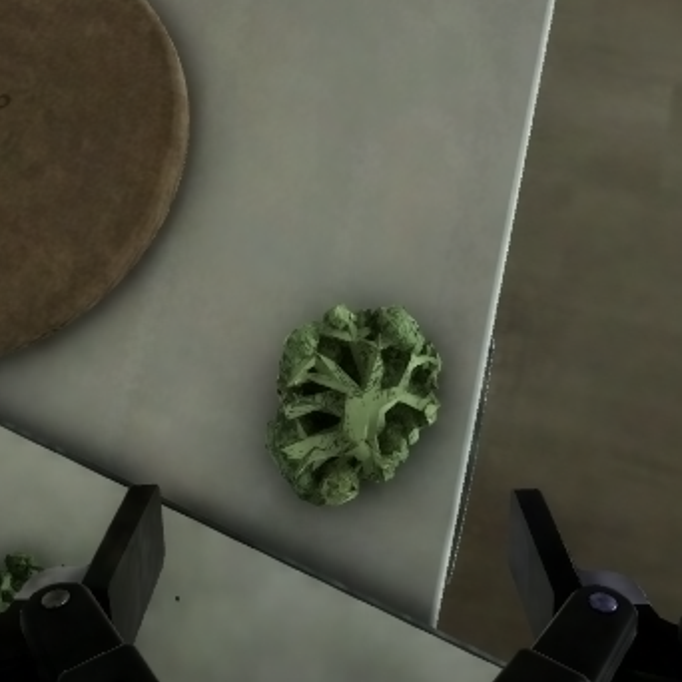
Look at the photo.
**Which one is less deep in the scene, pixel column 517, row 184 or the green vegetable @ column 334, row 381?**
The green vegetable @ column 334, row 381

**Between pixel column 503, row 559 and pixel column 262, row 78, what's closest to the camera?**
Pixel column 262, row 78

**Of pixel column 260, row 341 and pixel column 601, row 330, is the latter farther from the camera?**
Yes

